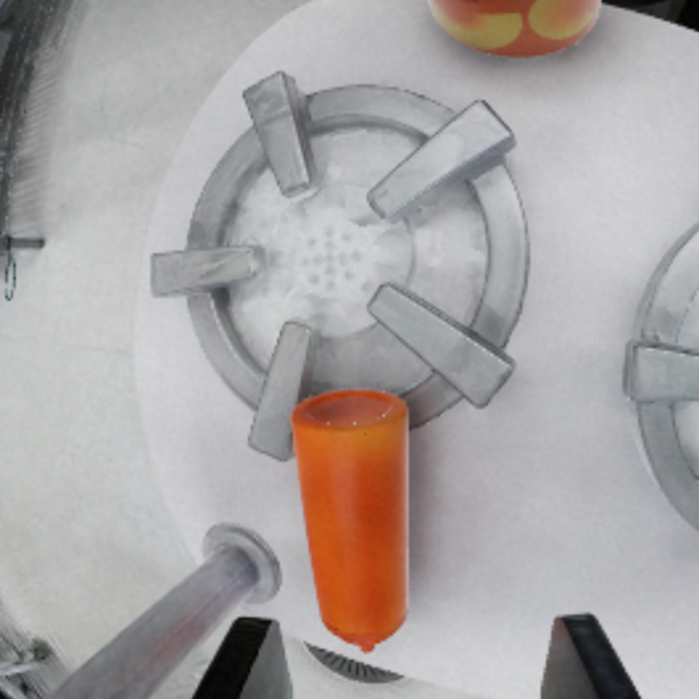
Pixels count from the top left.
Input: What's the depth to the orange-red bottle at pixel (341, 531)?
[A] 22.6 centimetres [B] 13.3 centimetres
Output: B
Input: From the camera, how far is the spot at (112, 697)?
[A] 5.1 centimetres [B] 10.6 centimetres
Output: B
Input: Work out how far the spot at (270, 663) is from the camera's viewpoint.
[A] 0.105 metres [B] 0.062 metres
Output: B
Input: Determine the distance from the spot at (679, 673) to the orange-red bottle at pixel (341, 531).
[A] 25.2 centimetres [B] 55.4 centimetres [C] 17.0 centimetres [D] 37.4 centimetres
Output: C
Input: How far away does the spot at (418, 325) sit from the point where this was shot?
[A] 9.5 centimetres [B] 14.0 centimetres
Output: B
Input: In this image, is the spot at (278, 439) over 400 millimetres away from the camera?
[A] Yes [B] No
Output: B
